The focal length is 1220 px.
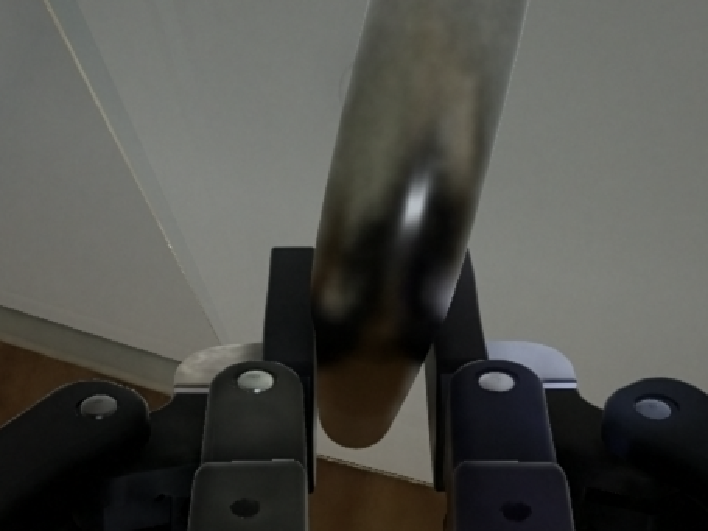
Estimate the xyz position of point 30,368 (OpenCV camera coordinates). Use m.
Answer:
(-0.342, 0.108, 1.298)

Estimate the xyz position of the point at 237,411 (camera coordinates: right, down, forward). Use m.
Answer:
(-0.014, 0.018, 0.150)

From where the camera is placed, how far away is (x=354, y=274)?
148mm

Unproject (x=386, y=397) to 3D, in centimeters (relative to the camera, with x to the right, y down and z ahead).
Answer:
(0.5, 2.2, 20.3)

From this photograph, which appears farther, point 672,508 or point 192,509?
point 672,508

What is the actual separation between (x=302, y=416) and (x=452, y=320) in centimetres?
3.3

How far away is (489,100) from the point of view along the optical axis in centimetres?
13.9

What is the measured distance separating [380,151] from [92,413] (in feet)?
0.15

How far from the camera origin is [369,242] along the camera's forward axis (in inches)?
5.68

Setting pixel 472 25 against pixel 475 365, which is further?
pixel 475 365

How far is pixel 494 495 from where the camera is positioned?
0.423 feet

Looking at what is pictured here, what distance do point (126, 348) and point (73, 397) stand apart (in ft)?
3.78

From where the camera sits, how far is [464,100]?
0.14 metres

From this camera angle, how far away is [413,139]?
0.14 meters

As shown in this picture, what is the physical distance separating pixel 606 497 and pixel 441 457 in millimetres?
26

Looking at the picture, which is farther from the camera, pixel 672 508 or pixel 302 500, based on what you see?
pixel 672 508

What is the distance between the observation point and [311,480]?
0.17 metres

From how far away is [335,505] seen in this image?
1.27 metres

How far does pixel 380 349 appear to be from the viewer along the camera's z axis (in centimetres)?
16.0
